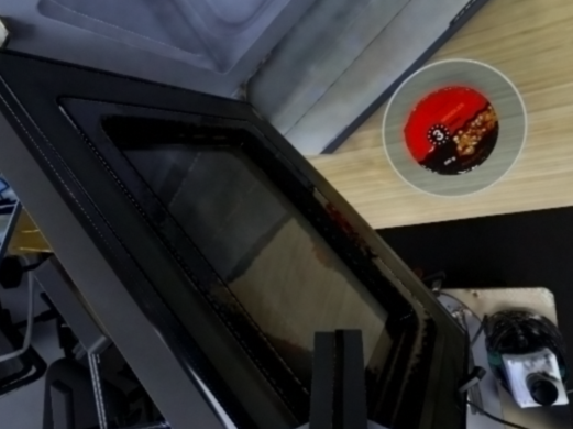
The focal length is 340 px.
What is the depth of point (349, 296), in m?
0.27
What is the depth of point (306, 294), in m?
0.24
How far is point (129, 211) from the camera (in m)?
0.17
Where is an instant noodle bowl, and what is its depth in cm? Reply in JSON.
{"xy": [450, 142], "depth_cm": 54.2}
